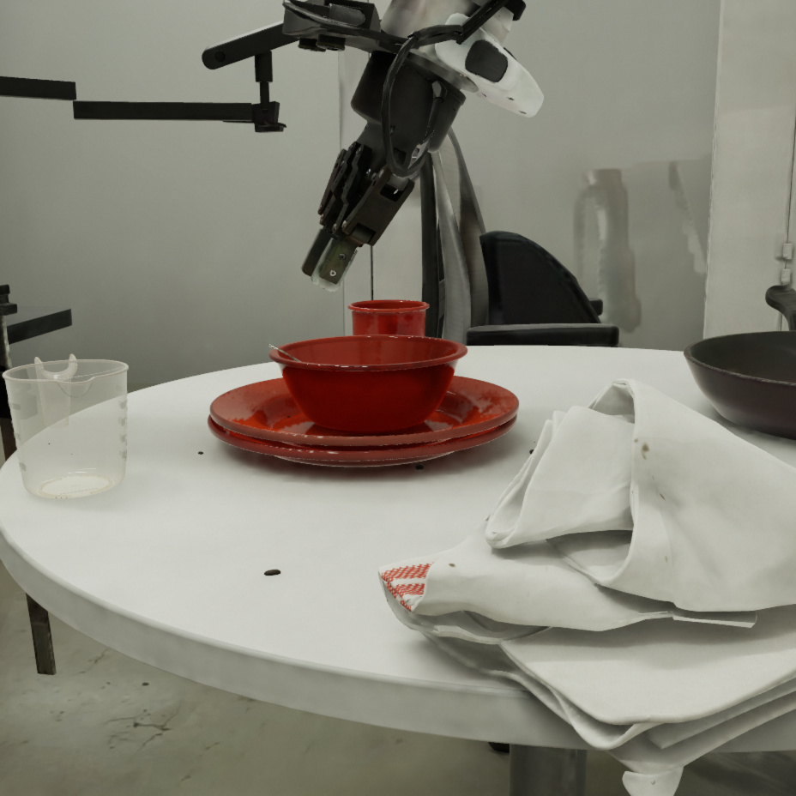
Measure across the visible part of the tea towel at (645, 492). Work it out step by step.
Physical size ≈ 10.3 cm
Edges: (638, 381), (653, 618)
Apparent size = √((653 - 638)² + (618 - 381)²) = 237 px
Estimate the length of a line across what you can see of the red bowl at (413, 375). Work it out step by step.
Physical size ≈ 13.3 cm
Edges: (285, 383), (450, 383)
Apparent size = 450 - 285 = 165 px
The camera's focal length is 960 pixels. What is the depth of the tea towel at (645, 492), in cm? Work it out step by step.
Depth = focal length × physical size / apparent size = 960 × 10.3 / 237 = 41.7 cm
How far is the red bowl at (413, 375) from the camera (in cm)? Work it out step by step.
Depth = focal length × physical size / apparent size = 960 × 13.3 / 165 = 77.4 cm
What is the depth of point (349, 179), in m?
0.71
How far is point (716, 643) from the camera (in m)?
0.40
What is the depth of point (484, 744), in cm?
165.7
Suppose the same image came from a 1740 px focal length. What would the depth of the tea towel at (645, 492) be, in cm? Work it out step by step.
Depth = focal length × physical size / apparent size = 1740 × 10.3 / 237 = 75.6 cm
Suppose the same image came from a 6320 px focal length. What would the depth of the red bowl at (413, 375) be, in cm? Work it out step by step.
Depth = focal length × physical size / apparent size = 6320 × 13.3 / 165 = 509.4 cm
